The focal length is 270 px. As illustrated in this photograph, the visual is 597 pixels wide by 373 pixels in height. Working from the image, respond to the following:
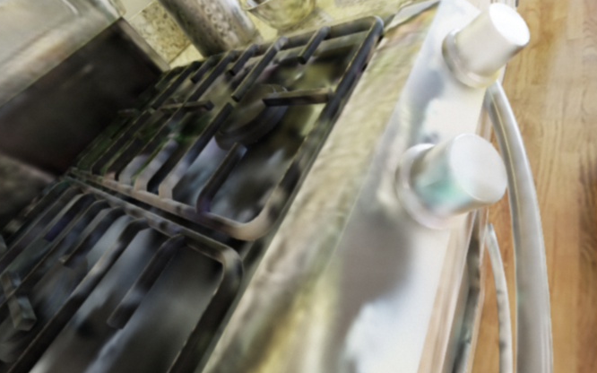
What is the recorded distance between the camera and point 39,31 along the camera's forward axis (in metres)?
0.40

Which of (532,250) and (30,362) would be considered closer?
(532,250)

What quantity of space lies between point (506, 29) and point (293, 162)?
0.16 meters

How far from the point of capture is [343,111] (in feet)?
0.63

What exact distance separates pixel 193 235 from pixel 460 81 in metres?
0.22

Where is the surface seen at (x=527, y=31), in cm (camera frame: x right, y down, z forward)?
(15.0, -10.1, 16.2)

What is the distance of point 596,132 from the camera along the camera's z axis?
0.93 metres

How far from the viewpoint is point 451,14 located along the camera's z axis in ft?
0.69

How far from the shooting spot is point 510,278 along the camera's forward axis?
82.7 centimetres

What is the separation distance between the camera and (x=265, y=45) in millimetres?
340

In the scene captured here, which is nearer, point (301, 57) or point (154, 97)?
point (301, 57)

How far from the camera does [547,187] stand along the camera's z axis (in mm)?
913

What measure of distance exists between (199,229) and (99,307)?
3.86 inches

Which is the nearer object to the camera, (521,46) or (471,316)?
(521,46)

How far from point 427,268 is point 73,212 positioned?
0.35 m

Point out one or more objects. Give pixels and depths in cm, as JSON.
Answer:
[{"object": "stove knob", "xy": [493, 42], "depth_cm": 15.8}, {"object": "bowl", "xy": [294, 12], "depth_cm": 38.5}, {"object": "cast iron stove grates", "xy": [178, 241], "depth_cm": 18.5}]

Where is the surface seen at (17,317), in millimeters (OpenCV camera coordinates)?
(-212, 99, 222)

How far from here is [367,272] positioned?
0.435ft
